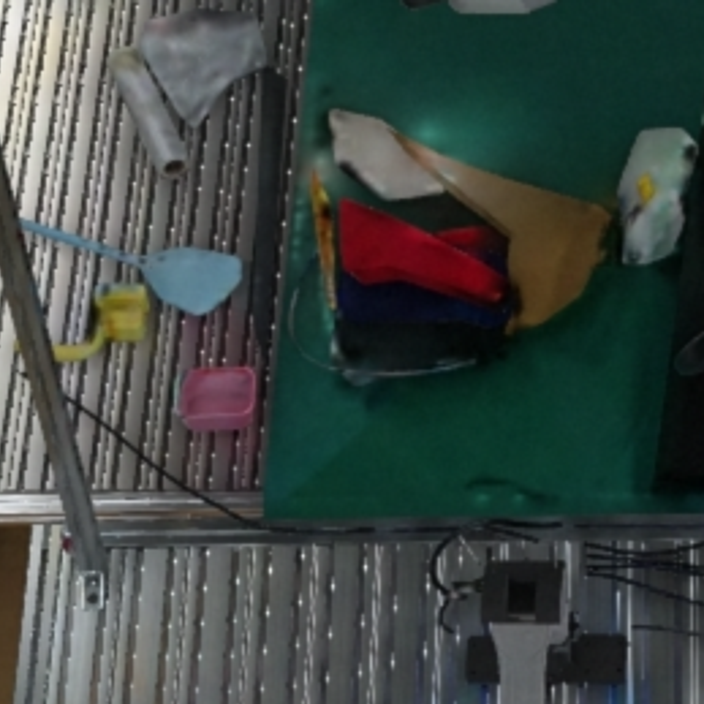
Input: Determine the physical width of the white plastic bag at pixel column 667, row 199. (Unit: meters) Leave out the unit.
Output: 0.09
Input: how far the white plastic bag at pixel column 667, row 199 from the pink basket at pixel column 199, row 400
(Unit: meters) Leave out the unit.
Output: 0.69
